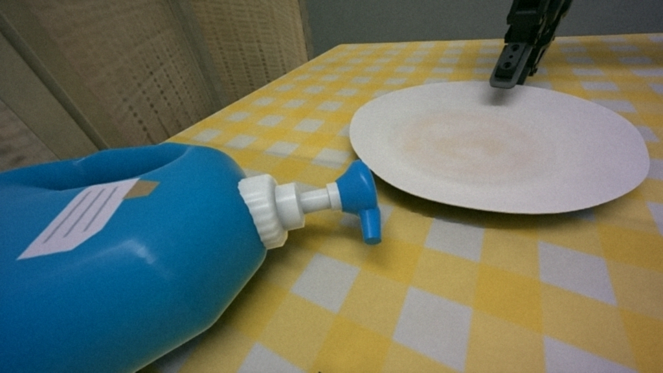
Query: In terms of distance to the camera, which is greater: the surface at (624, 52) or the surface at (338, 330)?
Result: the surface at (624, 52)
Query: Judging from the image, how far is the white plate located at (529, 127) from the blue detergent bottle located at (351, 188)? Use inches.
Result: approx. 7.8 inches
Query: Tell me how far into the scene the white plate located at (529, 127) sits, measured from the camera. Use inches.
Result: approx. 8.7 inches
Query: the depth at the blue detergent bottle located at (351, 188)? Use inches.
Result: approx. 5.0 inches
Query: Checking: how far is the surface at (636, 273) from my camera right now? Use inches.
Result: approx. 4.7 inches
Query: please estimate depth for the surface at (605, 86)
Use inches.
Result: approx. 10.6 inches
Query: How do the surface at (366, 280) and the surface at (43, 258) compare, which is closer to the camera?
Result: the surface at (43, 258)
